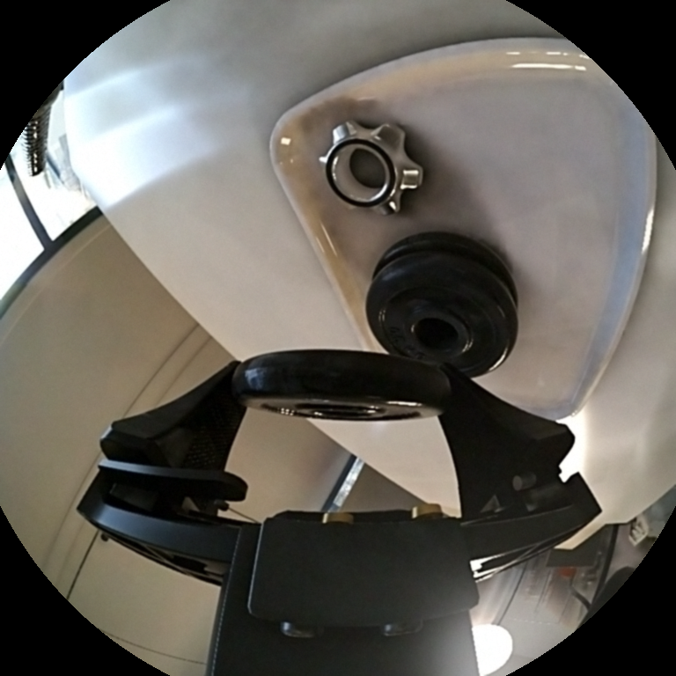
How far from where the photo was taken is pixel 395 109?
84mm

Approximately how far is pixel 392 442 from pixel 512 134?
0.45 meters

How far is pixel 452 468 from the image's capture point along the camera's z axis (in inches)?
15.75

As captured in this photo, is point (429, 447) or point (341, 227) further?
point (429, 447)

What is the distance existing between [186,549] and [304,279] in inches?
8.06

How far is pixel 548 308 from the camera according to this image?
0.12m

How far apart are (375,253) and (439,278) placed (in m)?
0.06

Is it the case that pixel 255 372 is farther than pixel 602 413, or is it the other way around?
pixel 602 413

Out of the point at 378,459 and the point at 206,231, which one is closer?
the point at 206,231

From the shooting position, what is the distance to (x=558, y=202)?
76 mm

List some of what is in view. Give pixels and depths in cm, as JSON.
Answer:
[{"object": "black plate", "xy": [408, 396], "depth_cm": 7.1}, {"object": "silver nut", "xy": [408, 176], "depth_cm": 10.0}]

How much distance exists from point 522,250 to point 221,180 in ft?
0.70

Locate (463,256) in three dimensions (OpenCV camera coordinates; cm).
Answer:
(6.0, -3.9, 11.1)

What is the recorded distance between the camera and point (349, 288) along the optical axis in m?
0.19

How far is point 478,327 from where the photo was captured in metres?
0.12

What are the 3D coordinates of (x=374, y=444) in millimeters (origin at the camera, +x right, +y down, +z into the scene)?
(73, 212, 486)

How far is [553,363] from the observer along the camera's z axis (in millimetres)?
139

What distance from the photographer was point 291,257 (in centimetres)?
20.2
